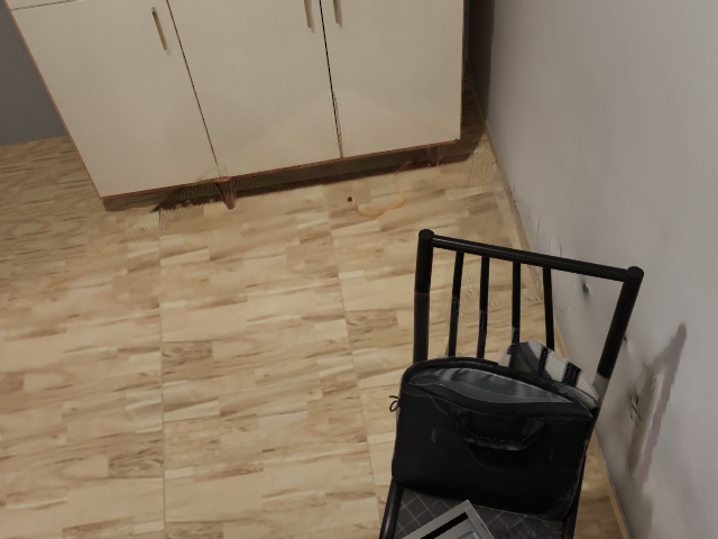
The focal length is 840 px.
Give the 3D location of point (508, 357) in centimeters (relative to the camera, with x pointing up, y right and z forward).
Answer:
(-17.3, 29.4, 165.8)

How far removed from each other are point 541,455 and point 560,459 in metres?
0.041

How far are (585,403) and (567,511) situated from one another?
240 mm

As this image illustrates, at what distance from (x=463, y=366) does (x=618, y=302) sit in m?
0.357

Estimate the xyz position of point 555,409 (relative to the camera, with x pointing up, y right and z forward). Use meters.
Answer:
(-0.267, 0.377, 1.614)

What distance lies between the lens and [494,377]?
1700 mm

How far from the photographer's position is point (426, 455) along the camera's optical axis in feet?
5.740

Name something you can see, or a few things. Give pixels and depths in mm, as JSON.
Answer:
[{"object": "black laptop bag", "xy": [484, 426], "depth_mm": 1635}, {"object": "black metal chair", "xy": [618, 332], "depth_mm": 1531}]

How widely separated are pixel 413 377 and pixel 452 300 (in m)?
0.205

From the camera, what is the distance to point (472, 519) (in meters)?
1.248

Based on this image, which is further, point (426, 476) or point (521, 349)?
point (426, 476)

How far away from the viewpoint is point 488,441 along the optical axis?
5.316 feet

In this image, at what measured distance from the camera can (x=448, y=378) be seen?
173.3 centimetres

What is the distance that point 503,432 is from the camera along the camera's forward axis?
1634 millimetres

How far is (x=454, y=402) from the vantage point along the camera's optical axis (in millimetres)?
1629

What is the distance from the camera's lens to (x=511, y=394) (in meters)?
1.699

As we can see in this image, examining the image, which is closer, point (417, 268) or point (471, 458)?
point (417, 268)
